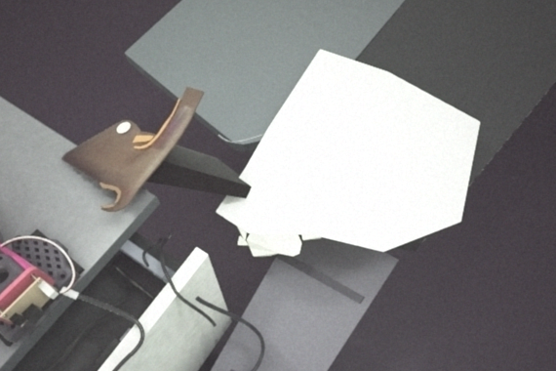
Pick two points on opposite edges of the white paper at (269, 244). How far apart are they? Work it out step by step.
Real size ≈ 8.2 cm
Edges: (239, 240), (300, 248)
Size in pixels = √((300 − 239)² + (248 − 240)²) = 62 px
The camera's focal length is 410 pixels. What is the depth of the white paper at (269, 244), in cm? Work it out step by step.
Distance = focal length × real size / size in pixels = 410 × 8.2 / 62 = 54.2 cm
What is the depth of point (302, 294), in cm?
61.0
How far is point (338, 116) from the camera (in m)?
0.621
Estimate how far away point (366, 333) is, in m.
1.109
